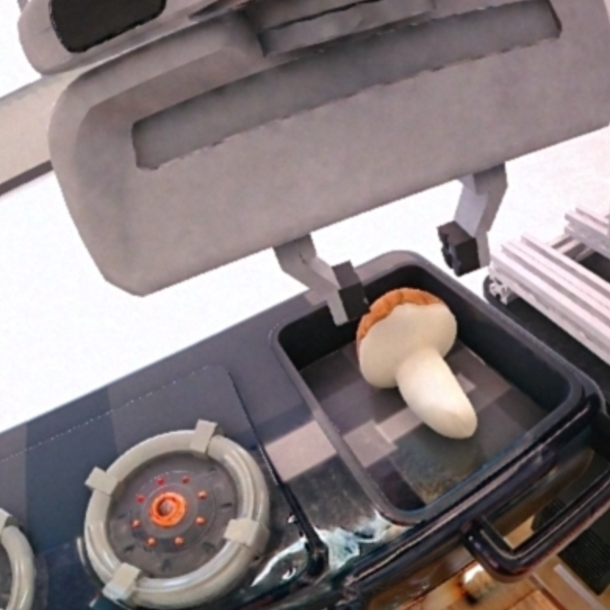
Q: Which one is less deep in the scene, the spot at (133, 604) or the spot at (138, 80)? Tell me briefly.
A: The spot at (138, 80), by the look of it.
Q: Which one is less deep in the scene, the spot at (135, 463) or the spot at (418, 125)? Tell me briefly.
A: The spot at (418, 125), by the look of it.
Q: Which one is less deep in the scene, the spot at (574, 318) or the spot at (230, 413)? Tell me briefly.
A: The spot at (230, 413), by the look of it.
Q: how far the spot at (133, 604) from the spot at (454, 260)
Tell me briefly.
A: ~18.1 cm
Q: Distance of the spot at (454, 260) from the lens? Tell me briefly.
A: Maybe 18.3 cm.
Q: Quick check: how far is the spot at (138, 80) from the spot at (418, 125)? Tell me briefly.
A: Roughly 8.3 cm in a straight line.
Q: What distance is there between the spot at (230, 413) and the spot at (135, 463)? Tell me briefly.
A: Around 4.9 cm.
